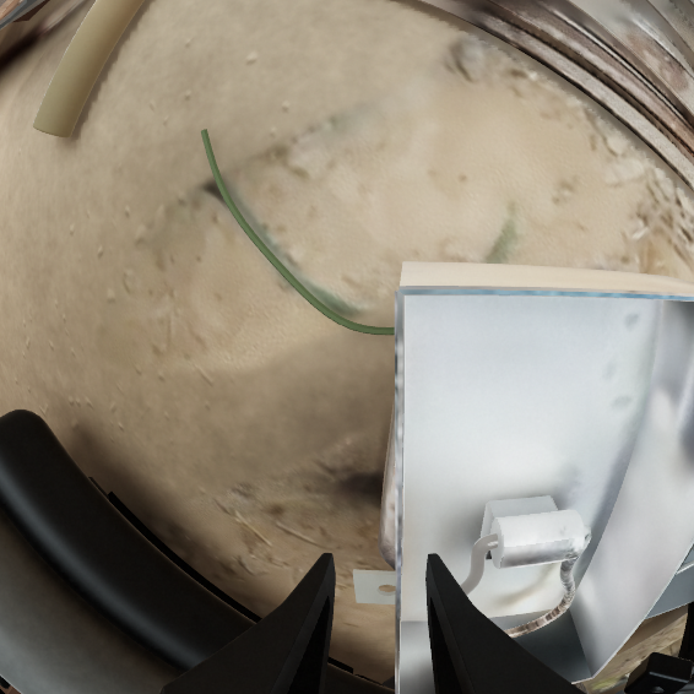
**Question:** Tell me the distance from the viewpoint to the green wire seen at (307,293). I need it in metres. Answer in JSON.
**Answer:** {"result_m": 0.183}

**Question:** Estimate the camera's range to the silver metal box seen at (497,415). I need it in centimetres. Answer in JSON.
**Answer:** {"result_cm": 11.7}

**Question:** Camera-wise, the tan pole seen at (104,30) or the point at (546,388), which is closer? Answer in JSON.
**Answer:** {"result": "point at (546,388)"}

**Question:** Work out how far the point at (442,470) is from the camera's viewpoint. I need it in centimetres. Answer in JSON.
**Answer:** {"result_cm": 12.7}

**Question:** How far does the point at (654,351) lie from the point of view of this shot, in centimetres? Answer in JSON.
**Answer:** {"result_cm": 10.1}

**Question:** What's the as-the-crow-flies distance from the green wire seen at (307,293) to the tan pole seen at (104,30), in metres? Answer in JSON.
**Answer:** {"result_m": 0.233}

